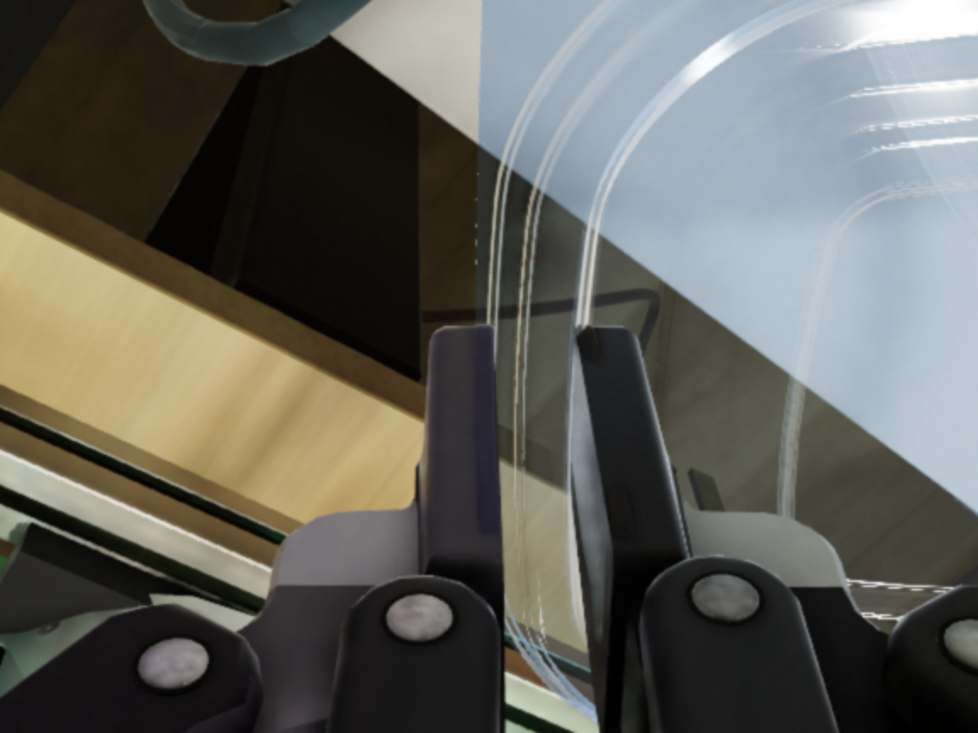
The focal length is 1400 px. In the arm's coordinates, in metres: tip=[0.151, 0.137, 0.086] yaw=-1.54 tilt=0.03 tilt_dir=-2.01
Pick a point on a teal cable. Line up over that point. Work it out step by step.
Teal cable: at (168, 9)
Where the gripper would land: (500, 23)
Offset right in the image ≈ -0.067 m
Offset up in the image ≈ -0.012 m
Image right, in the arm's axes = (cos(yaw), sin(yaw)) = (cos(-1.54), sin(-1.54)) = (0.031, -1.000)
Image up, in the arm's axes = (-sin(yaw), cos(yaw)) = (1.000, 0.031)
Move = offset right · image right + offset up · image up = -0.067 · (0.031, -1.000) + (-0.012) · (1.000, 0.031) = (-0.014, 0.067) m
Target = tip + move = (0.151, 0.137) + (-0.014, 0.067) = (0.137, 0.204) m
Length of the move = √((-0.014)² + 0.067²) = 0.068 m
Lined up before moving (within 0.02 m)? 0.068 ≥ 0.02, so no
